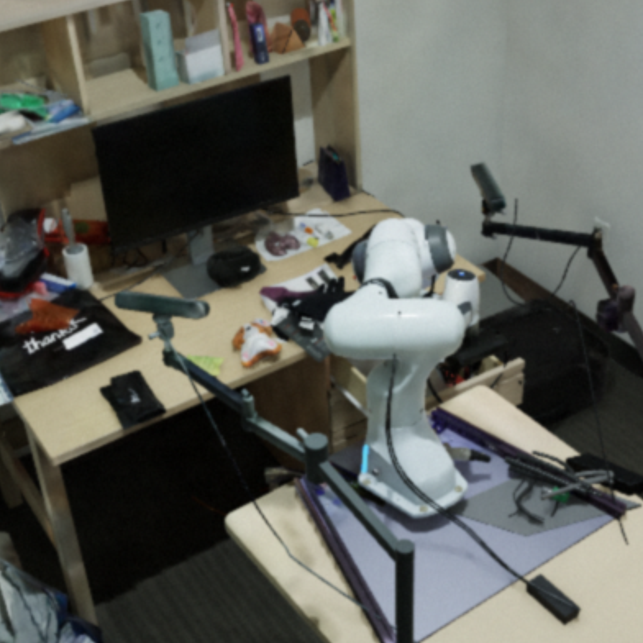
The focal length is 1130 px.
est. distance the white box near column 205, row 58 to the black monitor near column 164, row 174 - 0.33 m
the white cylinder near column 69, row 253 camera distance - 2.94 m
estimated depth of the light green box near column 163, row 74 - 2.86 m
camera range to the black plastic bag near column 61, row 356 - 2.76 m
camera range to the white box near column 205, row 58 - 2.89 m
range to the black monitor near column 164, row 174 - 2.82 m
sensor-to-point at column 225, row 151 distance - 2.87 m
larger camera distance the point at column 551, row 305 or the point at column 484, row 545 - The point at column 551, row 305
